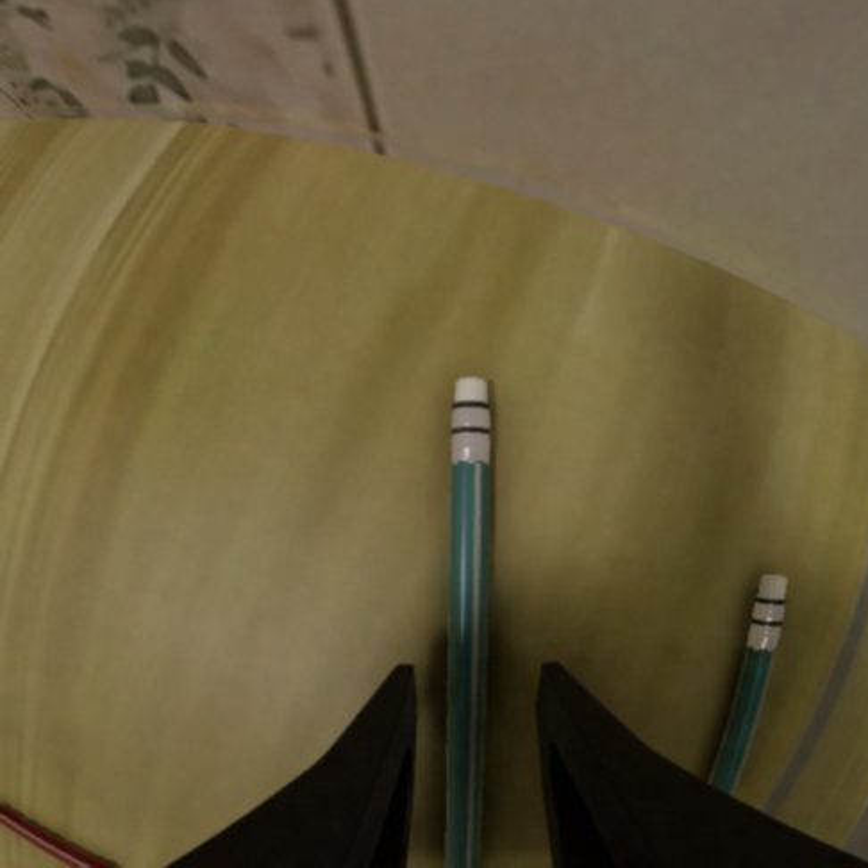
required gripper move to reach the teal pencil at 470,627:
0.0 inches left; 0.3 inches up; 0.3 inches forward
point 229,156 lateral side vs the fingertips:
left
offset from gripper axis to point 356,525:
1.0 inches left; 0.9 inches up
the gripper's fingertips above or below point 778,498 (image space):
below
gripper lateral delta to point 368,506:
0.9 inches left
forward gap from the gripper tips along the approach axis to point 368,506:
1.0 inches
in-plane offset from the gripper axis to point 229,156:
2.8 inches left; 4.5 inches up
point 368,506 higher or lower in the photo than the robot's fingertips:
higher
